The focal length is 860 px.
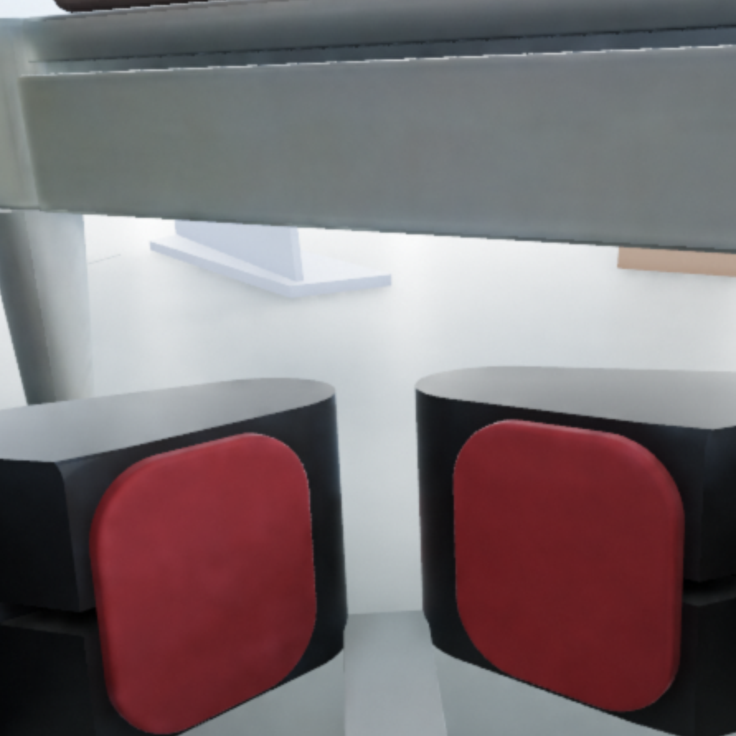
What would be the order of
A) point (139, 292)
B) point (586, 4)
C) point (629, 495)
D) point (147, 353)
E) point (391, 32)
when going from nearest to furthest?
point (629, 495)
point (586, 4)
point (391, 32)
point (147, 353)
point (139, 292)

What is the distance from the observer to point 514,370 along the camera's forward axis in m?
0.13

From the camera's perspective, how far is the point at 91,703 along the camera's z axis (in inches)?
3.79

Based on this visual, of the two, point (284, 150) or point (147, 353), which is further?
point (147, 353)

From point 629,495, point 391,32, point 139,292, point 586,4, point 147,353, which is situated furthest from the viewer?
point 139,292

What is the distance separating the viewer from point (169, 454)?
99mm

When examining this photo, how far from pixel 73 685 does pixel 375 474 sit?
186 mm

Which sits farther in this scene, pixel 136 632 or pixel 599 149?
pixel 599 149

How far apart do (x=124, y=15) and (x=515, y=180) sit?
0.13 m

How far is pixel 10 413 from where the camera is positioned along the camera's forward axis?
117 millimetres

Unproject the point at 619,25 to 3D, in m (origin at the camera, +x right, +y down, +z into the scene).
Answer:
(0.056, -0.077, 0.196)

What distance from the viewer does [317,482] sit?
4.57 inches

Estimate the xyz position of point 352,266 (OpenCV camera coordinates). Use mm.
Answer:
(-10, -62, 526)

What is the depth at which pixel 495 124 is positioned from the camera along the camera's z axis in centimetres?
21.0

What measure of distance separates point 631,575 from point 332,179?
162mm

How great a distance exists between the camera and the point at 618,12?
0.20 meters

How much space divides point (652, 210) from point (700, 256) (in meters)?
0.33

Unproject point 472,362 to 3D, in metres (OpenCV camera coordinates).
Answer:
(0.046, -0.002, 0.377)

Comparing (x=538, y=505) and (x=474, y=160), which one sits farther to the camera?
(x=474, y=160)

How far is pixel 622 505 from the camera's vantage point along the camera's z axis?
9.7 centimetres

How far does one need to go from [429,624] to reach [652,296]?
14.82 inches

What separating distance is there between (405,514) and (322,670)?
7.2cm

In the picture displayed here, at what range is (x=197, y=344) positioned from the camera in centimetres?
41.6
